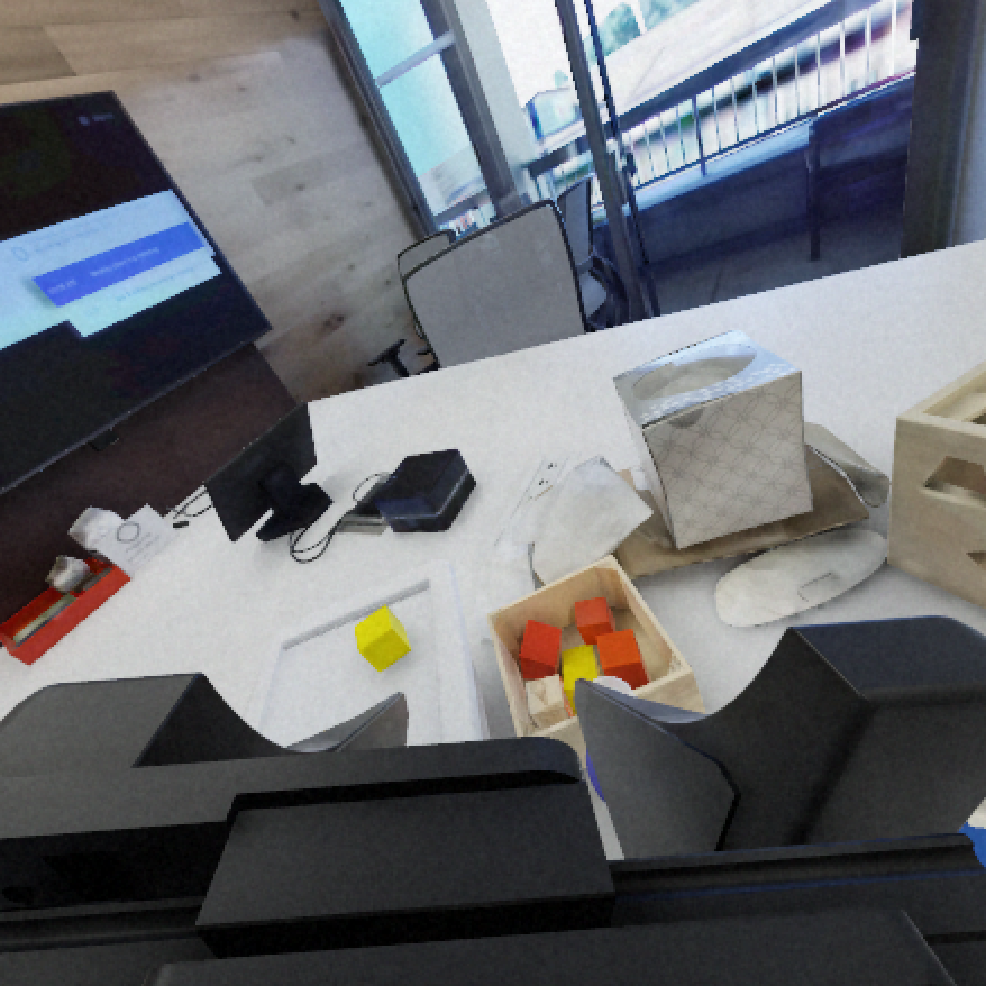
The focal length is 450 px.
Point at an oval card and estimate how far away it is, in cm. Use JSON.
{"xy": [771, 587], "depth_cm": 39.0}
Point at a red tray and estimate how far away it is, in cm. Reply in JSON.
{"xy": [102, 591], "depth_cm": 107.4}
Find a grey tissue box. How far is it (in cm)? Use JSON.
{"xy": [740, 425], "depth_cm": 33.3}
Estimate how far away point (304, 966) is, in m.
0.028
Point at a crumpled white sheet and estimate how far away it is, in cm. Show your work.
Position in the image: (567, 515)
Edges: (532, 560), (626, 482)
Size in pixels = √((626 − 532)² + (560 − 482)²) = 122 px
True size ≈ 12.4 cm
Depth = focal length × true size ÷ size in pixels = 450 × 12.4 ÷ 122 = 45.7 cm
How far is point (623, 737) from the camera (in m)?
0.107
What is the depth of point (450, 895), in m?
0.032
